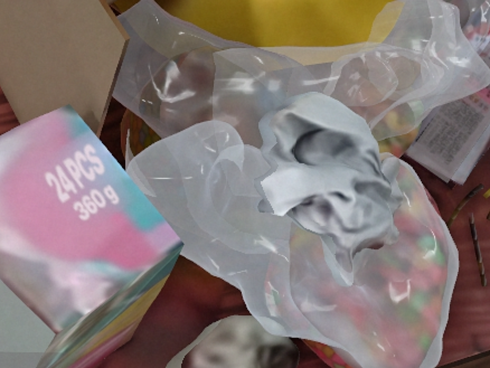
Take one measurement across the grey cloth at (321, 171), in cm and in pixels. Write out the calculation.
Real span ≈ 12.5 cm
Endpoints: (258, 128), (393, 221)
Span in the image = √((393 − 258)² + (221 − 128)²) = 164 px
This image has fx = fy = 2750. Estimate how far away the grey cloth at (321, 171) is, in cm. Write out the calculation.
Distance from the camera = focal length × real span / span in the image = 2750 × 12.5 / 164 = 209.6 cm
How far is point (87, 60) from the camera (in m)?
1.900
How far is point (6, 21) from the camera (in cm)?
204.4
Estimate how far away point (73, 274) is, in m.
1.893
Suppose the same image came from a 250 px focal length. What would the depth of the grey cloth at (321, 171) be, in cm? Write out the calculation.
Distance from the camera = focal length × real span / span in the image = 250 × 12.5 / 164 = 19.1 cm
